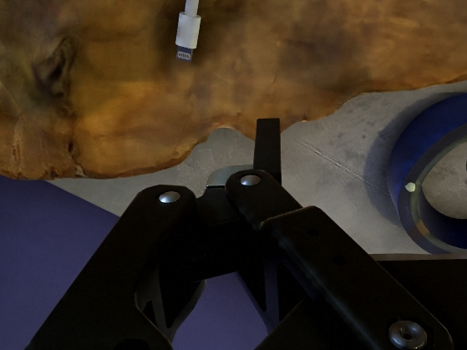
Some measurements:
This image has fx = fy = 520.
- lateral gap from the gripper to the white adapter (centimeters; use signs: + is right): -6.7
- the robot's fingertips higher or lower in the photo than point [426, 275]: higher
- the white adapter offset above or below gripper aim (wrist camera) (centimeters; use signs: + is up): 2.0
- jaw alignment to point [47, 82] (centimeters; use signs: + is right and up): -12.3, 0.2
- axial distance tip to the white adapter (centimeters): 6.0
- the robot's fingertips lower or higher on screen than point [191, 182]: higher
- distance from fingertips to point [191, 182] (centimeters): 14.8
